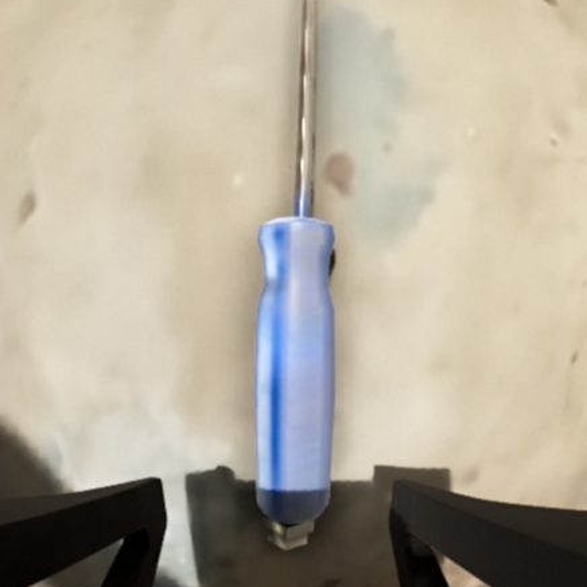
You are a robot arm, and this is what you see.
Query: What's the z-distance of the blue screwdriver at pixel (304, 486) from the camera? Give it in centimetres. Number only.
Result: 11.6
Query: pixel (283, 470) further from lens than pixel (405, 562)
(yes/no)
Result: yes
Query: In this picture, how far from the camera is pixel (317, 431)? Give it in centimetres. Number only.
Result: 11.6
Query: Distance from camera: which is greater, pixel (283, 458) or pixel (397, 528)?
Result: pixel (283, 458)
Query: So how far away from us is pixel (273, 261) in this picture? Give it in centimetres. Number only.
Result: 11.7
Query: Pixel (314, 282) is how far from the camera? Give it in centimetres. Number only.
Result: 11.7
